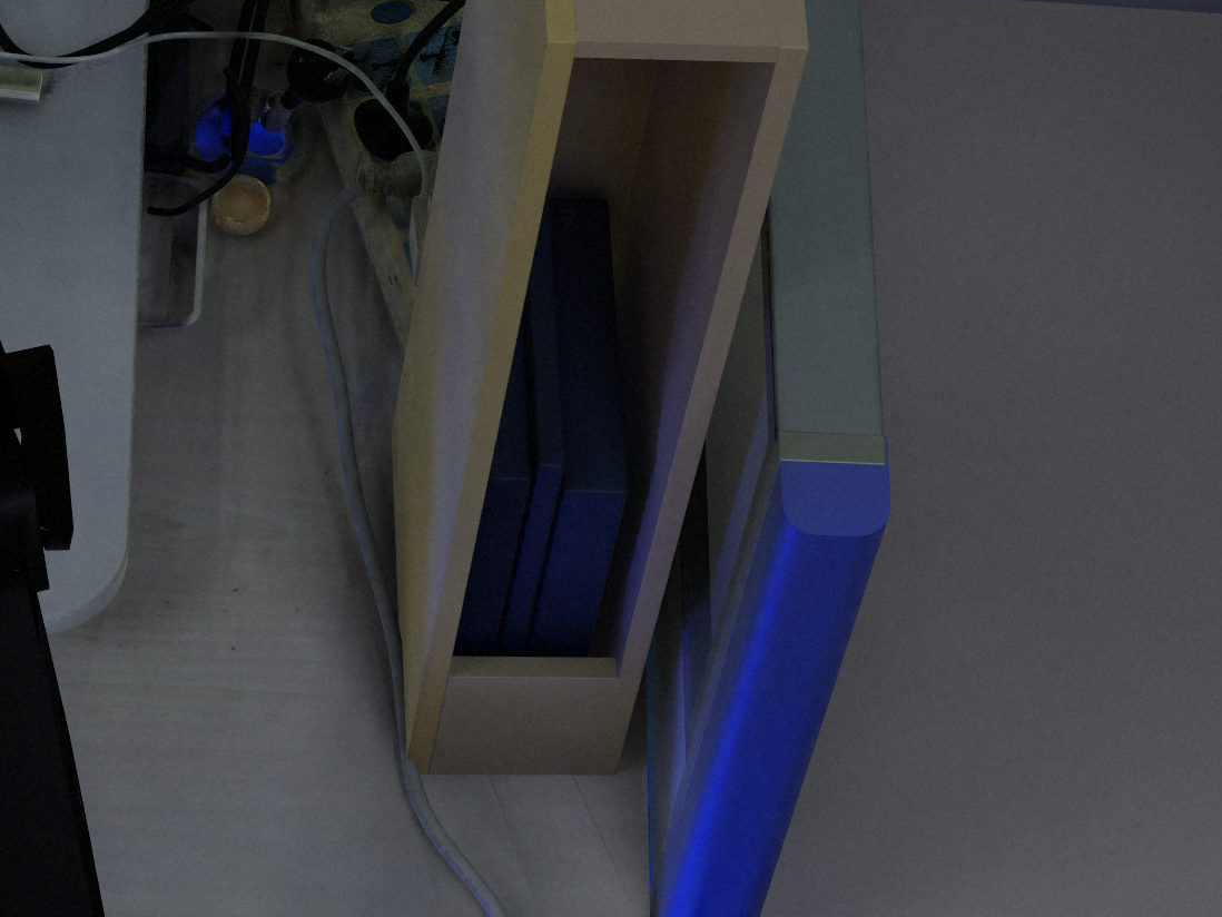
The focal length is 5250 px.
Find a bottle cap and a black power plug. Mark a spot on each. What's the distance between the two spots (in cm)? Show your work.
Bottle cap: pixel (232, 206), depth ≈ 274.3 cm
Black power plug: pixel (315, 72), depth ≈ 273.2 cm
Difference in the image plane ≈ 8.3 cm
Depth difference = 274.3 - 273.2 = 1.1 cm
Total distance = sqrt(difference in the image plane^2 + depth difference^2) = sqrt(8.3^2 + 1.1^2) = 8.4 cm
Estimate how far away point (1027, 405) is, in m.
2.74
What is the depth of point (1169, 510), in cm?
271.8
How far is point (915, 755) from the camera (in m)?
2.62
